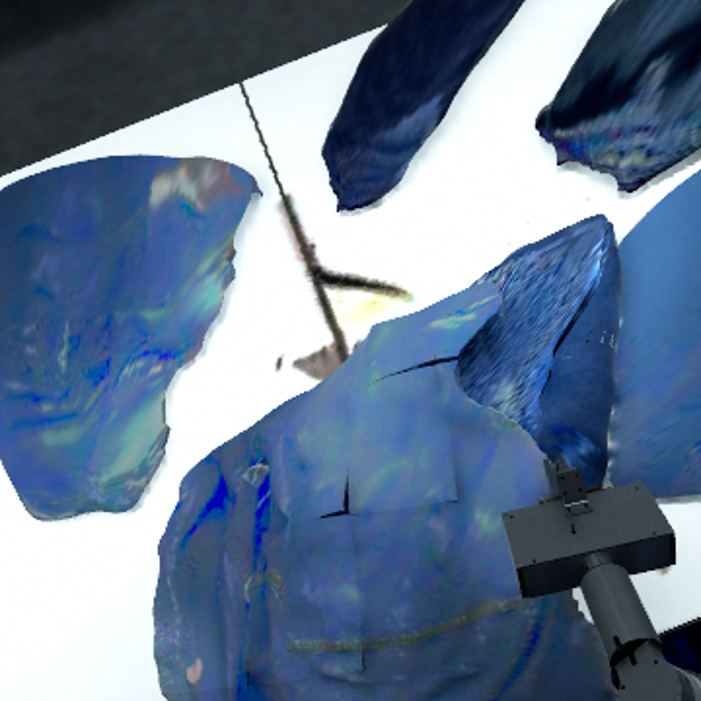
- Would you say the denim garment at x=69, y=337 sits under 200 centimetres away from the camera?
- Yes.
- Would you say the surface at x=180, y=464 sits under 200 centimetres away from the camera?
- Yes.
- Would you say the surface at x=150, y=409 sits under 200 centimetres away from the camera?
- Yes.
